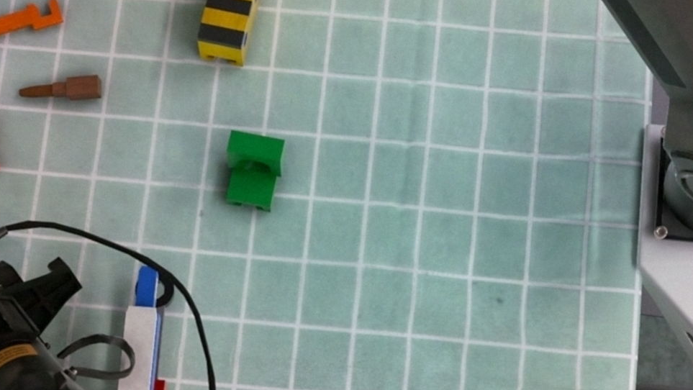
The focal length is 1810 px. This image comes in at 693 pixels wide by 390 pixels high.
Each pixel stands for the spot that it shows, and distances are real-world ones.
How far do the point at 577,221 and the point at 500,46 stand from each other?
144mm

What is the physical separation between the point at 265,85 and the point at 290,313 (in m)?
0.172

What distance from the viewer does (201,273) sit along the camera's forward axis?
1.274 meters

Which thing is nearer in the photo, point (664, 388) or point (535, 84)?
point (535, 84)

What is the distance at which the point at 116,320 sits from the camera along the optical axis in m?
1.261

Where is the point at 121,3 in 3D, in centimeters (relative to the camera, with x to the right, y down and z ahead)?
(-16.6, -14.1, 133.5)

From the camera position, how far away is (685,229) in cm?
126.8

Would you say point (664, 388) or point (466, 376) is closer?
point (466, 376)

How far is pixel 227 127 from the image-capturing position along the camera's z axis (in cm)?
130.7

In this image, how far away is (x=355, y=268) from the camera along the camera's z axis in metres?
1.274

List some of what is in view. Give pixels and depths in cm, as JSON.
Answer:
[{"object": "yellow black striped block", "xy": [222, 31], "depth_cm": 128.7}, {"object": "dark brown peg", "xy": [70, 89], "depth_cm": 130.1}, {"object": "green bracket", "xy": [253, 178], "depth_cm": 128.0}]

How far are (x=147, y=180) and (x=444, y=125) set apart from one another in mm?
218

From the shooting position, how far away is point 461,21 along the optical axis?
4.379 ft

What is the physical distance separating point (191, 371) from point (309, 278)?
0.345 feet

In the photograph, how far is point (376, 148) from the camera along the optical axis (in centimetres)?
130.3

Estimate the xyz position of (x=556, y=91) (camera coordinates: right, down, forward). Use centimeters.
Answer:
(15.3, -7.5, 131.9)

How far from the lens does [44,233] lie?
128.1 cm

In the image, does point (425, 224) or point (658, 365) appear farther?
point (658, 365)
